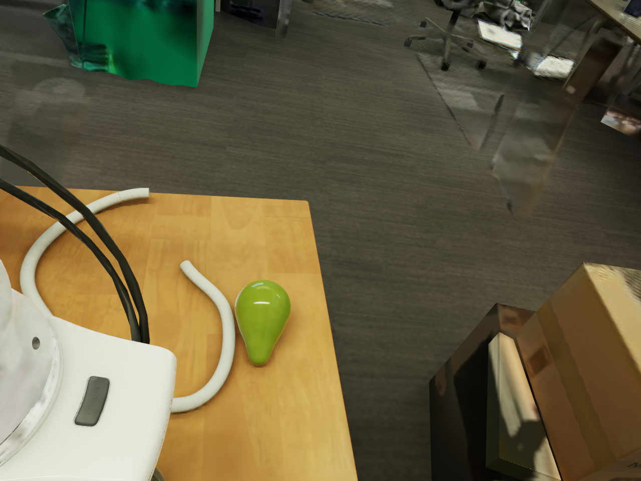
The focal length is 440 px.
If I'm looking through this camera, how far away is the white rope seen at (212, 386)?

0.451m

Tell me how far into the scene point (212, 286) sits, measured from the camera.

0.533m

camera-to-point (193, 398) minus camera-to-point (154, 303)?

-0.079m

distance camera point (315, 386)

0.488m

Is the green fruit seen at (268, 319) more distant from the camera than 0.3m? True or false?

true

